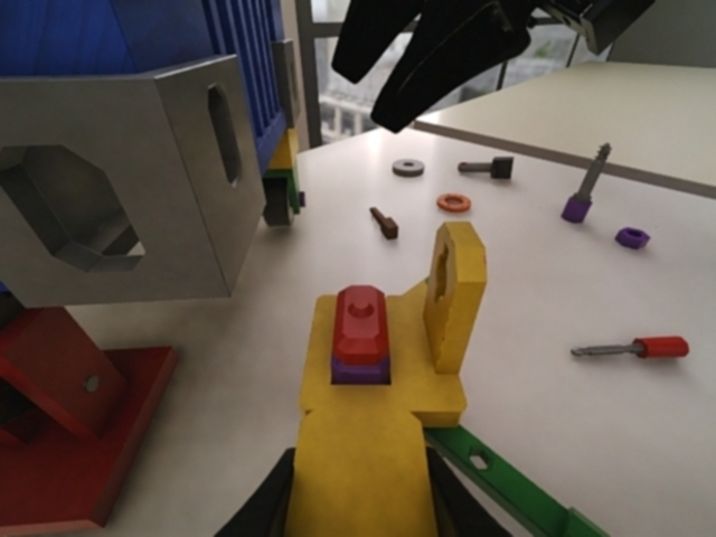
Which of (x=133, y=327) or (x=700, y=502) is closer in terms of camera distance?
(x=700, y=502)

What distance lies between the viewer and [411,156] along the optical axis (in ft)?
1.69

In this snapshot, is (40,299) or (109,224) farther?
(109,224)

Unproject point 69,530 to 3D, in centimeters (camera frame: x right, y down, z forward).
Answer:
(-12.8, 11.7, 14.0)

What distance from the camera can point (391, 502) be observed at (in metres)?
0.09

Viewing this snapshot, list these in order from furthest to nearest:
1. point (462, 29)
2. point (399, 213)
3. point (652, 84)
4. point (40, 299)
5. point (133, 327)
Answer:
point (652, 84)
point (399, 213)
point (133, 327)
point (462, 29)
point (40, 299)

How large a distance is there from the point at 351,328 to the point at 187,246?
0.07m

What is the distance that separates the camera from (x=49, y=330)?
0.13 meters

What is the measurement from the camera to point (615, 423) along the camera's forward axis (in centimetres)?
17.6

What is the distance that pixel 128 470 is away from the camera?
0.16m

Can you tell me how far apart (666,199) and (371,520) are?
503mm

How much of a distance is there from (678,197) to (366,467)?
51.3 cm

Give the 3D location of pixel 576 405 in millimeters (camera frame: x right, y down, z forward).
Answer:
(128, 80, 184)

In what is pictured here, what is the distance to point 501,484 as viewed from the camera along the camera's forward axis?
10.9cm

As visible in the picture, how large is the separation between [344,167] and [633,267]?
36.6 centimetres

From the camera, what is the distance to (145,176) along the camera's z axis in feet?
0.24

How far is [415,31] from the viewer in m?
0.14
